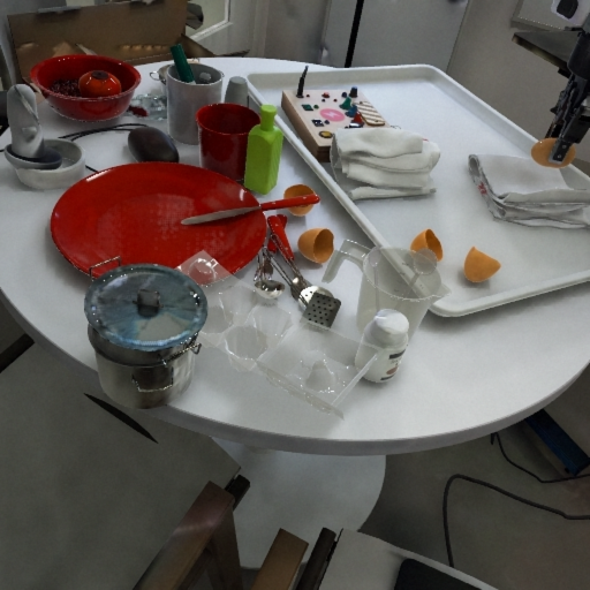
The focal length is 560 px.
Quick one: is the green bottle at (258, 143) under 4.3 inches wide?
yes

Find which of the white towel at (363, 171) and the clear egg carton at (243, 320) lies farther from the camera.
the white towel

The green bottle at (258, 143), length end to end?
roughly 4.8 inches

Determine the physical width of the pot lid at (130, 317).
roughly 4.1 inches

